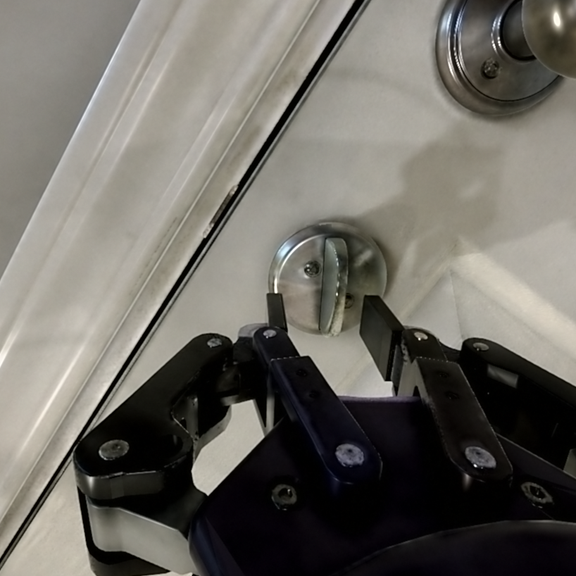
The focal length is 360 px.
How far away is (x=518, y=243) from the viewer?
19.8cm

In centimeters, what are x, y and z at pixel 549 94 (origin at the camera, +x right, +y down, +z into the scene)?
(12.7, -9.4, 17.1)

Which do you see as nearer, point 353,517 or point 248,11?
point 353,517

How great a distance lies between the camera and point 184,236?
0.180 m

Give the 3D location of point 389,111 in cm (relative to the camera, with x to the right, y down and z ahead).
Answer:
(4.9, -8.5, 16.7)

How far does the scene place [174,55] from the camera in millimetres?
131

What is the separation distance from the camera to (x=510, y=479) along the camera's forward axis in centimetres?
7.1

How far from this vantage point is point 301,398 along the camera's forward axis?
87 millimetres

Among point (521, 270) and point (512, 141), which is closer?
point (512, 141)

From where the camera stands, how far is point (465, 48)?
15.2 cm

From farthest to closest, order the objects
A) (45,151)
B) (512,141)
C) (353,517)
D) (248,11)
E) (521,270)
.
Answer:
(521,270) > (512,141) > (45,151) > (248,11) > (353,517)

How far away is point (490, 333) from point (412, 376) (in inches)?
5.63

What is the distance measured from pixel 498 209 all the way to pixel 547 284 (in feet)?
0.184

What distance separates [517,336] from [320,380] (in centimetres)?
19.0

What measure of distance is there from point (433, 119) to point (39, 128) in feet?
0.598

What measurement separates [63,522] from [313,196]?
0.263 meters

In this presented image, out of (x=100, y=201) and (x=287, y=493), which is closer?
(x=287, y=493)

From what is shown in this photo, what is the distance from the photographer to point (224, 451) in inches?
9.07

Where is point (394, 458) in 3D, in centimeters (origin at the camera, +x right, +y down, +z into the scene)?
(2.3, 3.6, 8.1)

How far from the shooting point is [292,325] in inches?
7.74

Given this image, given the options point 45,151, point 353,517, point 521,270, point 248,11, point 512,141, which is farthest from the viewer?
point 521,270

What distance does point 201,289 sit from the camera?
0.191 m

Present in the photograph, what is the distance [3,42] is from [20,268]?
9.5 cm
